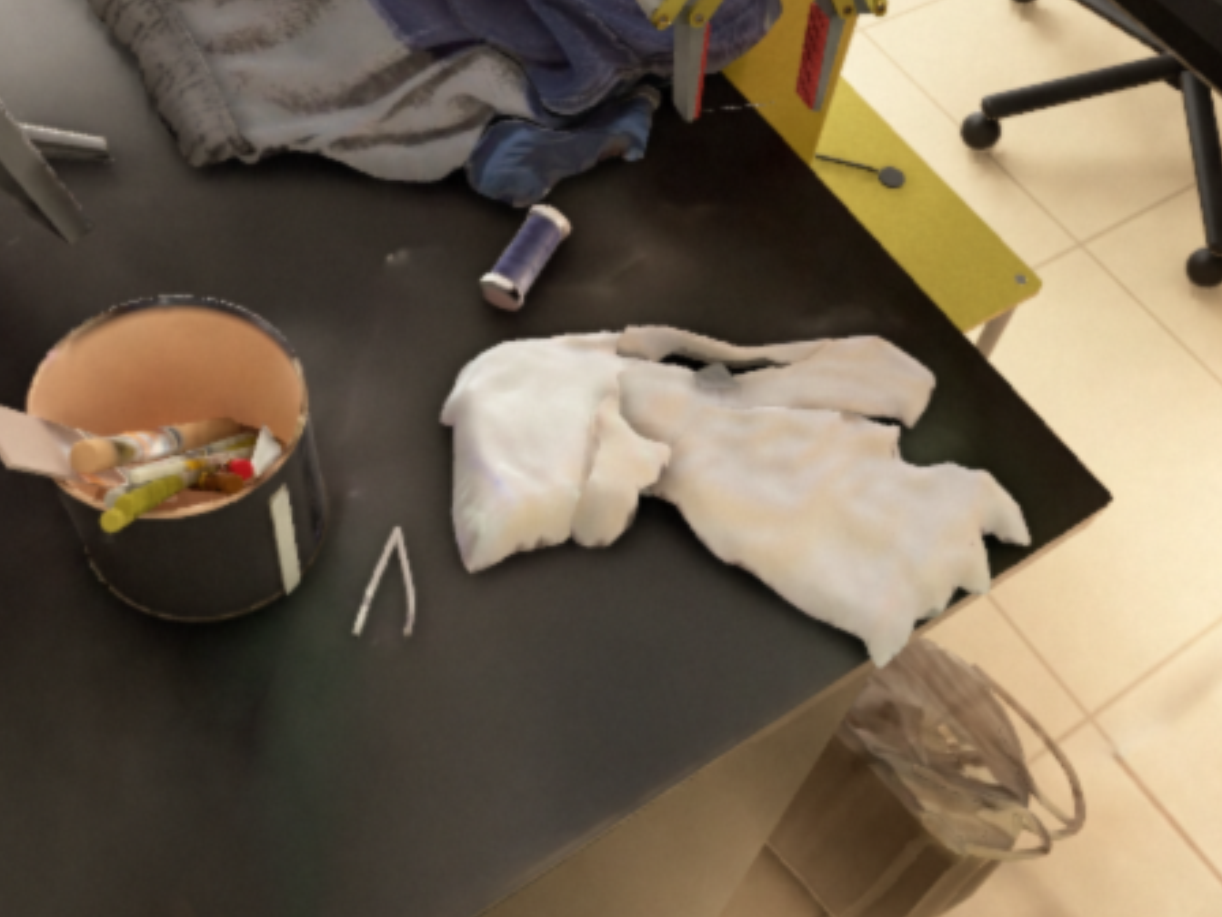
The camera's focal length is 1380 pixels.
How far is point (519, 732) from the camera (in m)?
0.554
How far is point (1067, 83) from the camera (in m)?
1.844
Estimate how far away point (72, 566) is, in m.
0.574
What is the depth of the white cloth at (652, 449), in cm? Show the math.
Real size: about 27.5 cm
Endpoints: (446, 401), (1030, 537)
Size in the image = sqrt((1030 - 446)^2 + (537 - 401)^2) = 600 px
Distance = focal length * real size / size in the image = 1380 * 27.5 / 600 = 63.2 cm
